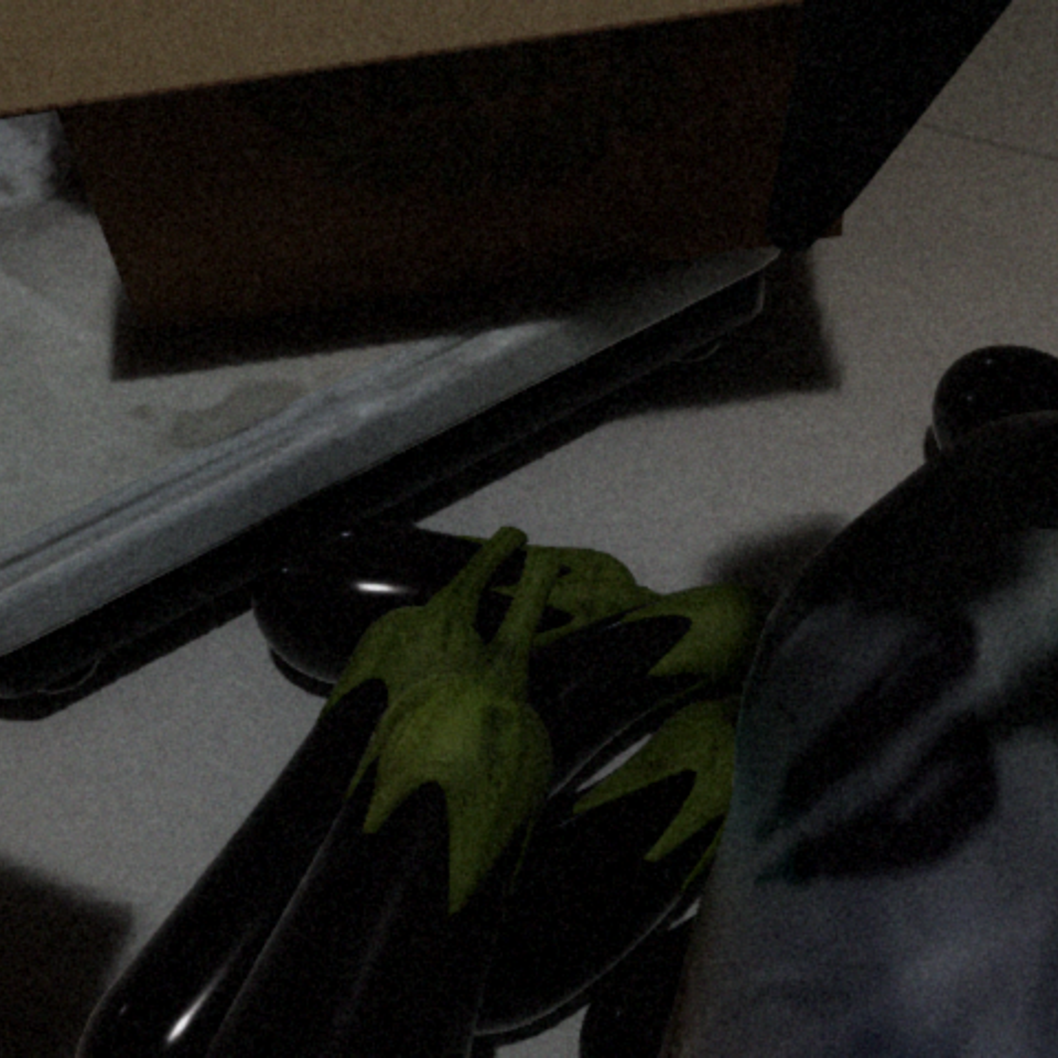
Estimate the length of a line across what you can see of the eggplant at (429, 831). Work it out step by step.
True size ≈ 5.8 cm
Opposite edges: (348, 789), (517, 877)
Apparent size = sqrt((517 - 348)^2 + (877 - 789)^2) = 191 px
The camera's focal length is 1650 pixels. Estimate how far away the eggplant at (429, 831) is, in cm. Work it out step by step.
Distance from the camera = focal length * true size / apparent size = 1650 * 5.8 / 191 = 50.1 cm
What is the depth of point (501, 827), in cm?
48.9
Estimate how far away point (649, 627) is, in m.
0.610
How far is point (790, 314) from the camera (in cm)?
78.0
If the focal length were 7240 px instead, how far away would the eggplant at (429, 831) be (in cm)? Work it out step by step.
Distance from the camera = focal length * true size / apparent size = 7240 * 5.8 / 191 = 219.9 cm
